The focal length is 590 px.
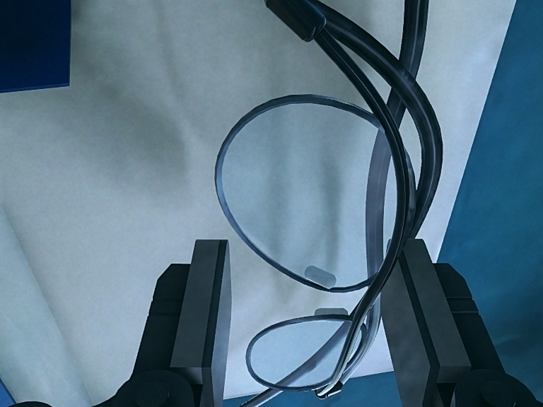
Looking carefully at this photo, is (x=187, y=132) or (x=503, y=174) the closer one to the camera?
(x=187, y=132)

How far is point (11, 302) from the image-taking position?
0.464 feet

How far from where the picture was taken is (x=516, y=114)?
5.97 inches

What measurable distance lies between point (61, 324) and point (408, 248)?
0.106 metres

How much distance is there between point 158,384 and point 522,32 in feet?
0.362

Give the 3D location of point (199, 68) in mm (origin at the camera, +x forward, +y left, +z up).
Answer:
(120, 15, 28)

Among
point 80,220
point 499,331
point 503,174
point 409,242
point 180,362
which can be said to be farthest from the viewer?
point 499,331

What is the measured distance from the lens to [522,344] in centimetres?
24.2

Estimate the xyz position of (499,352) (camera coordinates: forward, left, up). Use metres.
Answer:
(0.244, -0.095, -0.062)

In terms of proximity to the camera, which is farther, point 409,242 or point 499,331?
point 499,331

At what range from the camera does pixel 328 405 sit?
247 millimetres

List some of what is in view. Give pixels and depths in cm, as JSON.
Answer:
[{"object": "eyeglasses", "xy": [331, 160], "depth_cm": 9.9}]

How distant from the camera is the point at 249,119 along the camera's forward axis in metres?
0.095

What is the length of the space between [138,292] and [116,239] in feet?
0.076

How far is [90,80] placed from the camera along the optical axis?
0.118 m

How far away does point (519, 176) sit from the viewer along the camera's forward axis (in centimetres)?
16.9

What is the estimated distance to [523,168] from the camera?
16.7 centimetres

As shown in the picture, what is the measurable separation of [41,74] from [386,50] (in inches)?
2.19
